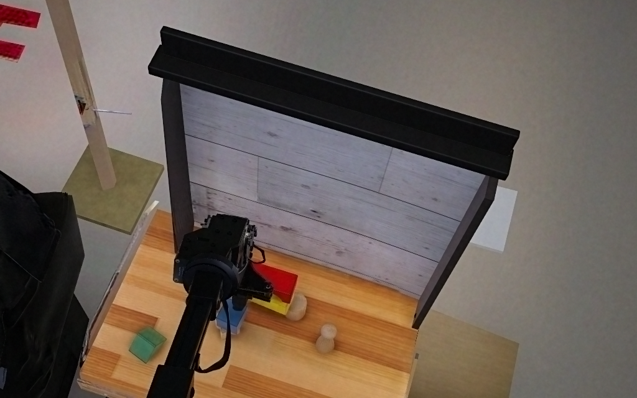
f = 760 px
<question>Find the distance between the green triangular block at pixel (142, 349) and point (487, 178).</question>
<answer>49.1 centimetres</answer>
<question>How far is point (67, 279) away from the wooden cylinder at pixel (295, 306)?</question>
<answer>47.2 centimetres</answer>
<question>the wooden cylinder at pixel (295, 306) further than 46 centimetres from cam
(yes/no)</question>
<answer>yes</answer>
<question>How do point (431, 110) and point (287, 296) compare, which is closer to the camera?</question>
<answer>point (431, 110)</answer>
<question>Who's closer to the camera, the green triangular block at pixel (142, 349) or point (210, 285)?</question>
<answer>point (210, 285)</answer>
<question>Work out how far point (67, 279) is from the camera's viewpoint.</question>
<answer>125.2 centimetres</answer>
